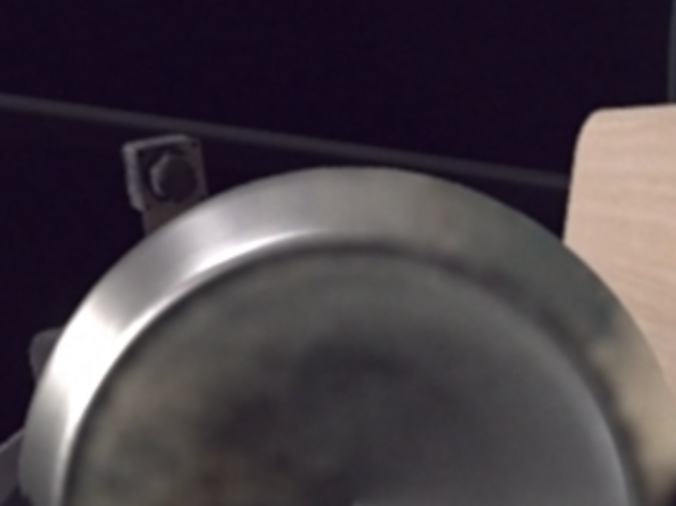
How far does the camera sit from the spot at 266,478 (millimeters)? -> 90 millimetres.
Give the depth of the spot at 423,208 relative to the camera. Answer in millimeters. -> 85 millimetres.
Range to the spot at 435,449 (millimeters)? -> 90 millimetres.
